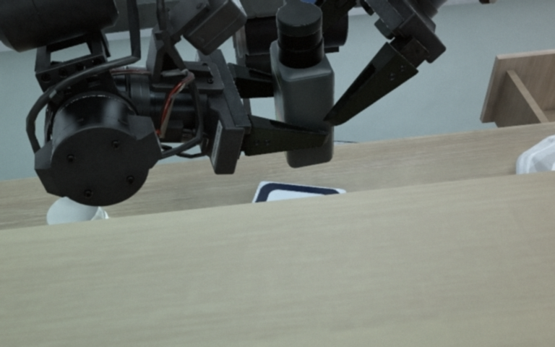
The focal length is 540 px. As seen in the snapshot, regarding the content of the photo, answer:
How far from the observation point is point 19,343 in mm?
225

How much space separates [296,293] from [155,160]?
0.152 m

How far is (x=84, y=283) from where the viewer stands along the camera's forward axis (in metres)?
0.243

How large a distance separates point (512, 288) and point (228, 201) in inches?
17.32

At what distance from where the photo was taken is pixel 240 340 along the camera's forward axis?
21.9 centimetres

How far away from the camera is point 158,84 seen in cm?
39.4

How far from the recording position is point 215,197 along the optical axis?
644 millimetres

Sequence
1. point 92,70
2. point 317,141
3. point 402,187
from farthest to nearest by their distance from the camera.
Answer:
point 317,141
point 92,70
point 402,187

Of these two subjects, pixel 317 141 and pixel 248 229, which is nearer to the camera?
pixel 248 229

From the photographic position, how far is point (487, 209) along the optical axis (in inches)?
10.18

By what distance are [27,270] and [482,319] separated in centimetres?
20.1

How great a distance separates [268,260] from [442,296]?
0.076m

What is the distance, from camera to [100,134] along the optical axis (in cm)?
32.0

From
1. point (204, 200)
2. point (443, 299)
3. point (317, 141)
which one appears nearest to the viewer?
point (443, 299)

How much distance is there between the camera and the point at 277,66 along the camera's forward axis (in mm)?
426

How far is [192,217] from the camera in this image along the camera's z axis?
26.7 cm

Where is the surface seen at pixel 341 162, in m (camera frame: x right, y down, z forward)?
(0.079, -0.014, 0.672)

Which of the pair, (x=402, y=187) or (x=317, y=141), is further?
(x=317, y=141)

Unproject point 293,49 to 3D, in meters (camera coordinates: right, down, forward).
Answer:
(0.012, -0.093, 0.409)

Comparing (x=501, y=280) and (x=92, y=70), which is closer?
(x=501, y=280)

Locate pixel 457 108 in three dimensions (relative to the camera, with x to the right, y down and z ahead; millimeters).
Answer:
(610, -220, 1843)

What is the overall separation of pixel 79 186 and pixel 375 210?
183 millimetres
